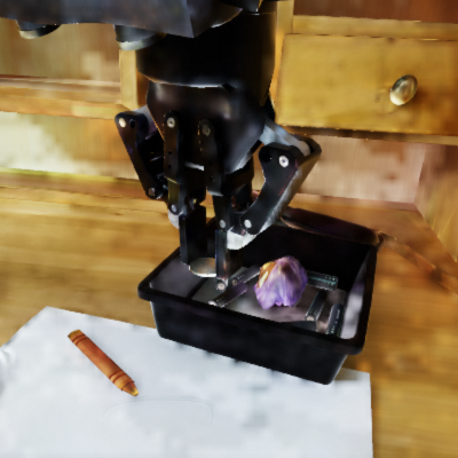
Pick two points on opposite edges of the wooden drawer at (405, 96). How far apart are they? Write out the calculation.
Actual size ~ 7.8 cm
Opposite edges: (404, 132), (408, 38)
Apparent size = sqrt((408 - 404)**2 + (132 - 38)**2) = 94 px
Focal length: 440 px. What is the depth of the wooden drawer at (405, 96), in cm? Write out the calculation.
Distance = focal length * actual size / apparent size = 440 * 7.8 / 94 = 36.5 cm
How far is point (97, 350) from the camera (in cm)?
33.5
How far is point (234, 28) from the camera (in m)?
0.199
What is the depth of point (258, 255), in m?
0.466
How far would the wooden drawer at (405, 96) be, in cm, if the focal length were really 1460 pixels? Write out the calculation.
Distance = focal length * actual size / apparent size = 1460 * 7.8 / 94 = 121.1 cm
